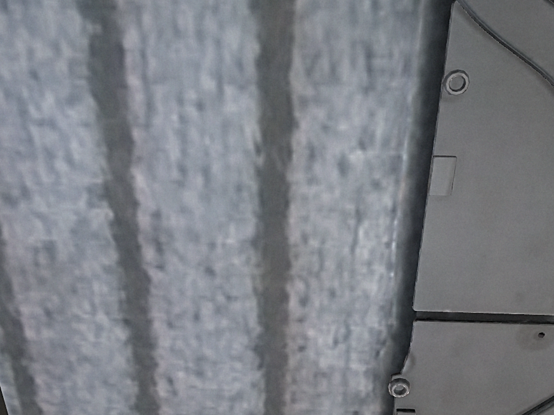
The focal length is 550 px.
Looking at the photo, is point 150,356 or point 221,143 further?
point 150,356

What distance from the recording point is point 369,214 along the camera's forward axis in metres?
0.129

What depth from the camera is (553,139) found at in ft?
0.360

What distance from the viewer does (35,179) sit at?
128mm

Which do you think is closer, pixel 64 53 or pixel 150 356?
pixel 64 53

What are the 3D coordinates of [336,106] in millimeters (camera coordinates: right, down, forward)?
(13, -22, 119)

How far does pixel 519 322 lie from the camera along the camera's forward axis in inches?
5.08

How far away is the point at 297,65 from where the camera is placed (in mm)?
115

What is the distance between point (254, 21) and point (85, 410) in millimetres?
118

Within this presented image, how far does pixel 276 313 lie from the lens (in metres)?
0.141

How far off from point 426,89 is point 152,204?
0.221ft

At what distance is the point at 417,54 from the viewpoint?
114 millimetres

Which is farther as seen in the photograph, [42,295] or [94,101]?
[42,295]

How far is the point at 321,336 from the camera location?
0.472 feet

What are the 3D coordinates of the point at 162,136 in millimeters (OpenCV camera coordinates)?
(-26, -16, 123)

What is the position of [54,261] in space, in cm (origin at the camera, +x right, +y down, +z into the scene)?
(-5.6, 1.4, 13.7)

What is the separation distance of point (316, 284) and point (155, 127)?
55 mm

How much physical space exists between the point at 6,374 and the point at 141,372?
39 mm

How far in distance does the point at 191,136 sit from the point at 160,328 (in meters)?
0.054

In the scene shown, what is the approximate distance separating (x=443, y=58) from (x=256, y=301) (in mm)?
73

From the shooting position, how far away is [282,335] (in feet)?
0.473
